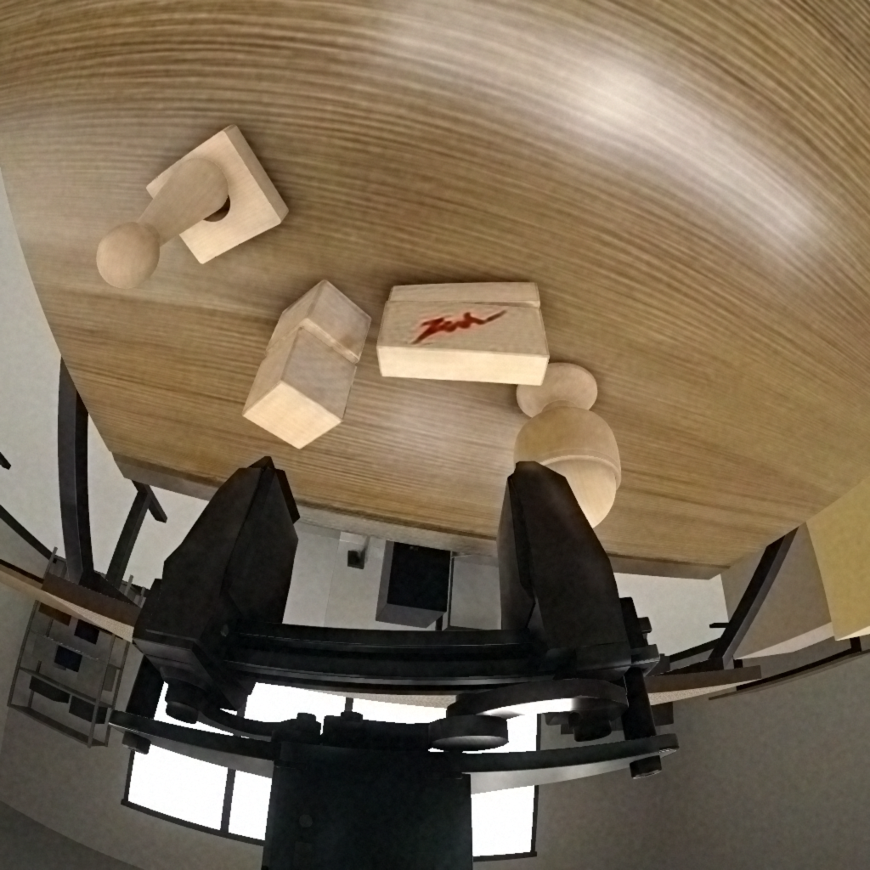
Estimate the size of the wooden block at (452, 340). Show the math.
True span ≈ 6.1 cm
Opposite edges: (378, 337), (547, 346)
Span in pixels = √((547 - 378)² + (346 - 337)²) = 169 px
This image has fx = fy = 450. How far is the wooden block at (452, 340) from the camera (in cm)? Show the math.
Distance from the camera = focal length · true span / span in pixels = 450 · 6.1 / 169 = 16.2 cm
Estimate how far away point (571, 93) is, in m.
0.11
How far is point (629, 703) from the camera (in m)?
0.07
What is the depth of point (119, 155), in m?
0.13
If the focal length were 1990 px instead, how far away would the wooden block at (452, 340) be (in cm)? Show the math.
Distance from the camera = focal length · true span / span in pixels = 1990 · 6.1 / 169 = 71.8 cm
